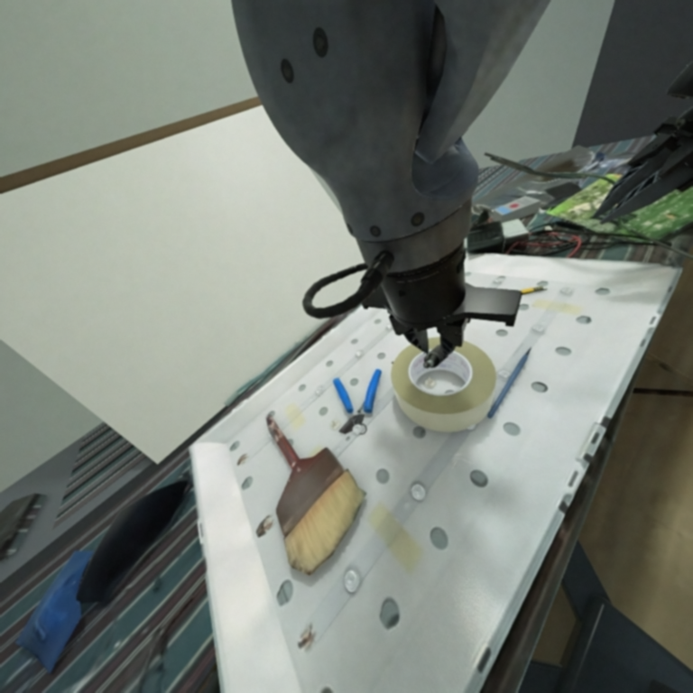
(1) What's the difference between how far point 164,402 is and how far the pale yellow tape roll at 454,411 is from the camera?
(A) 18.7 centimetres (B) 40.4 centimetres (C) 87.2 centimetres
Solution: A
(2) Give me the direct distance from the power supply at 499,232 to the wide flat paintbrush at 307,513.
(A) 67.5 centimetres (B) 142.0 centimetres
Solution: A
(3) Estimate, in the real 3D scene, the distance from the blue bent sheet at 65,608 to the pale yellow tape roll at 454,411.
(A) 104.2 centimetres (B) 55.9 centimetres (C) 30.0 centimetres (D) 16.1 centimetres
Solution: B
